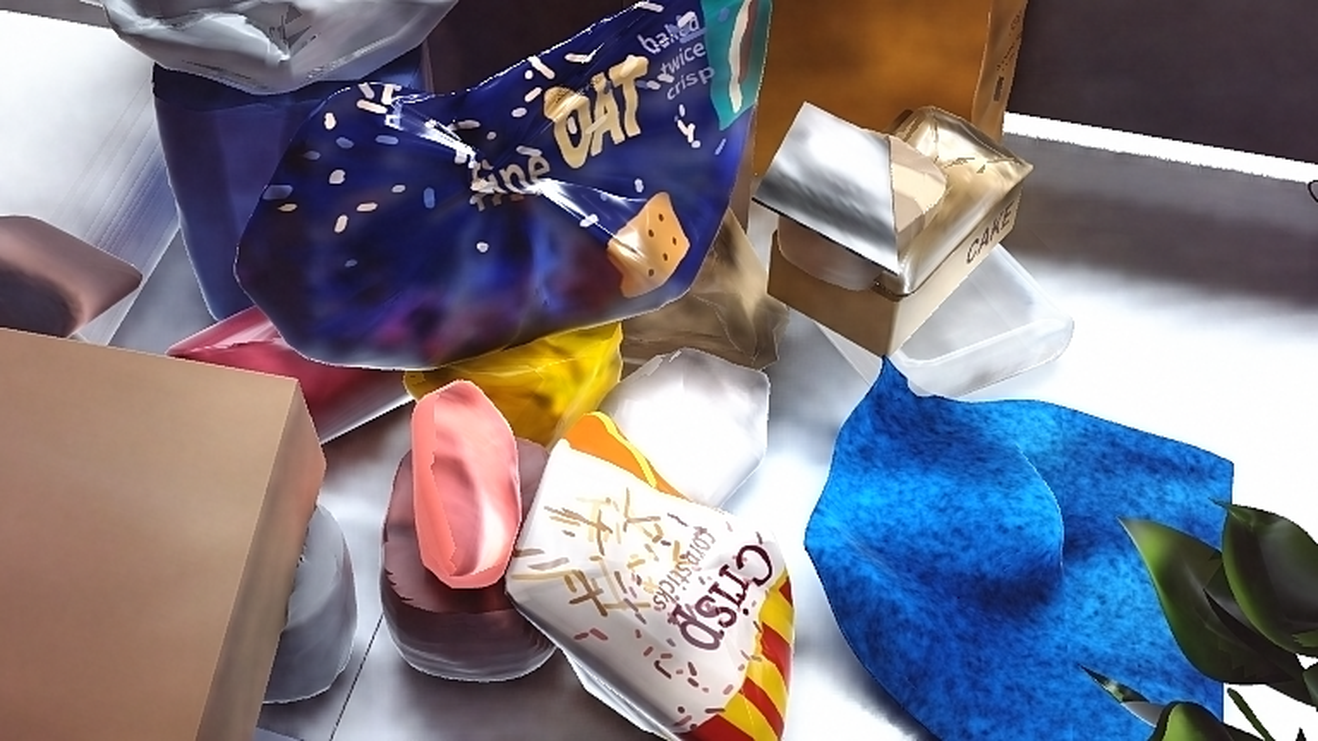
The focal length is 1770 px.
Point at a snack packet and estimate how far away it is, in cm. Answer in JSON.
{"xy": [642, 553], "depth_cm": 75.3}
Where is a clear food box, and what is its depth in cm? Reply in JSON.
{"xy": [1008, 309], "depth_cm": 90.4}
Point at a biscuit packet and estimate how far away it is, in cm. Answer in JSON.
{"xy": [568, 148], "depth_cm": 78.5}
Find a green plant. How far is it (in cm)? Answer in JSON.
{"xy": [1212, 611], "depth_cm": 50.8}
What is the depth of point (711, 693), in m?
0.741
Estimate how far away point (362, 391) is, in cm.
85.8
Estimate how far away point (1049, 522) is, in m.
0.812
